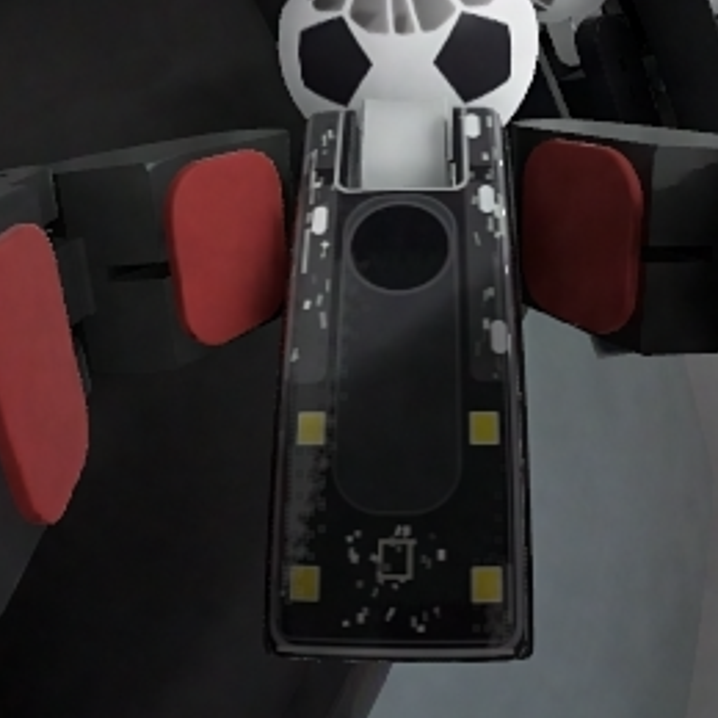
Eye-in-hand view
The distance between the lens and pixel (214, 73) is 24.6 cm.
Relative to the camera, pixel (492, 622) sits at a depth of 10.0 cm.
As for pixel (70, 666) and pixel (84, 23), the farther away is pixel (84, 23).
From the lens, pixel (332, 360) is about 11.9 cm away.
